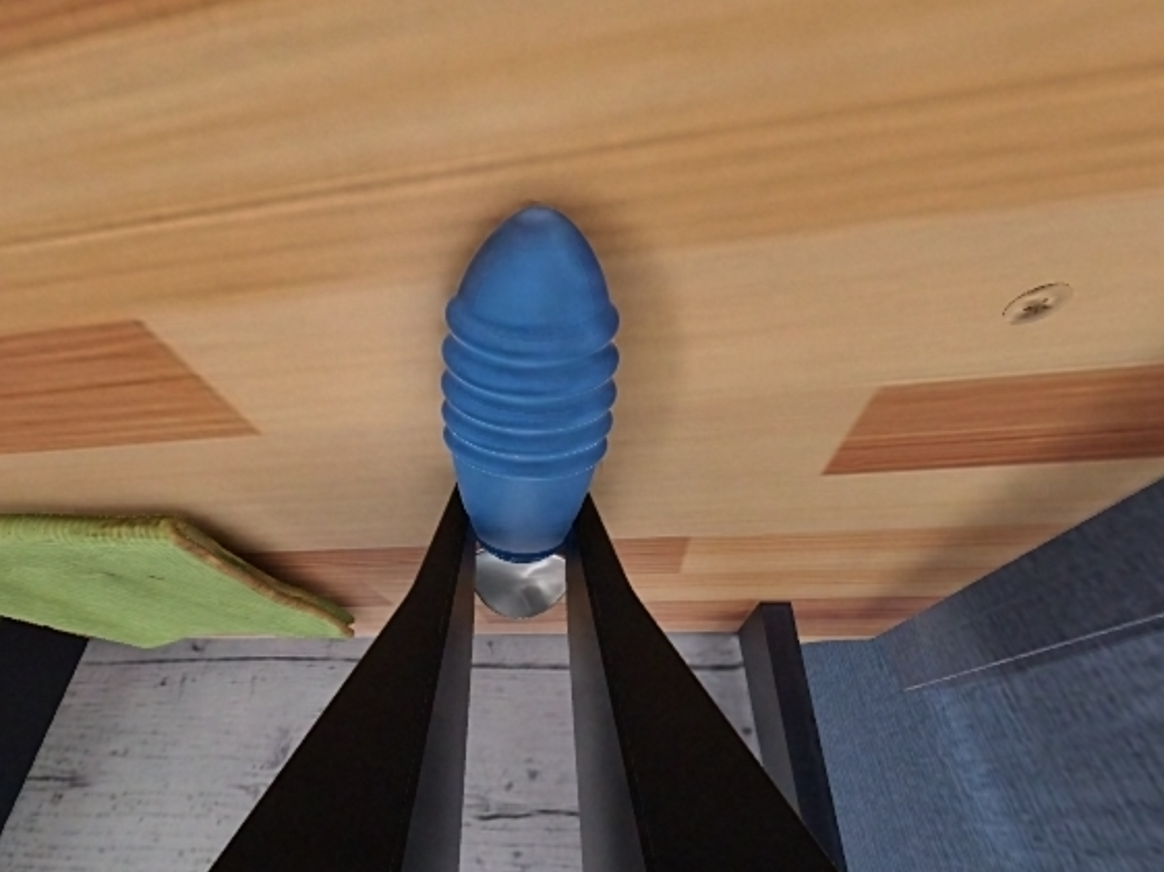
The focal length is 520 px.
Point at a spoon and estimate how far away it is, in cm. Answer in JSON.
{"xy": [535, 448], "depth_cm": 6.8}
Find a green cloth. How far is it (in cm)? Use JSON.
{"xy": [32, 566], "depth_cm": 14.6}
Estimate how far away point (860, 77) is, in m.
0.047
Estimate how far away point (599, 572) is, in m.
0.080
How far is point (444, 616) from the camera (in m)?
0.074
